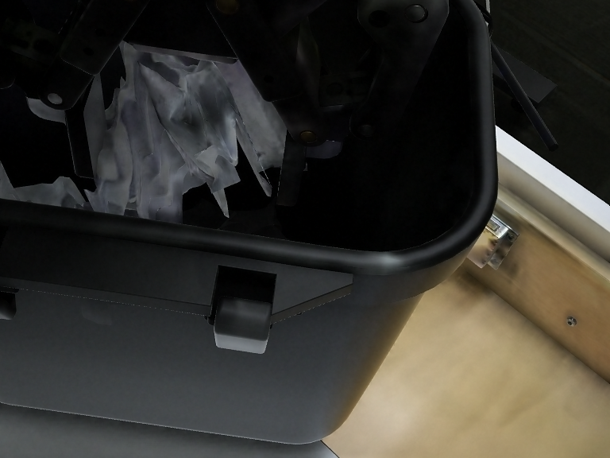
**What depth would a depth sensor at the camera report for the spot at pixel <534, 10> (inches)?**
73 inches

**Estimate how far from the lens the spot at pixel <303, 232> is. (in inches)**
15 inches

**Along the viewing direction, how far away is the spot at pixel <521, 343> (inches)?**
22 inches

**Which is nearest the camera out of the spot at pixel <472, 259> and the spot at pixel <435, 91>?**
The spot at pixel <435, 91>

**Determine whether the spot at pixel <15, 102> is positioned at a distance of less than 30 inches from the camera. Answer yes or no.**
Yes

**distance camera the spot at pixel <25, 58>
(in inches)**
9 inches

